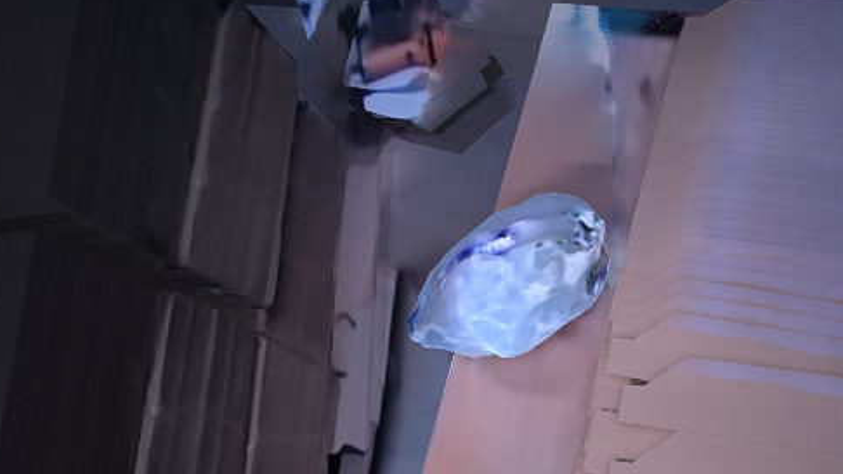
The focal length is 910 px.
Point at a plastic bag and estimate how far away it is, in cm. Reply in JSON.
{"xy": [531, 282], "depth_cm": 119.5}
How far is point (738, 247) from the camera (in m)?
1.19
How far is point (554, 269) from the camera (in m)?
1.20
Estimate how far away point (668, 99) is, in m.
1.33
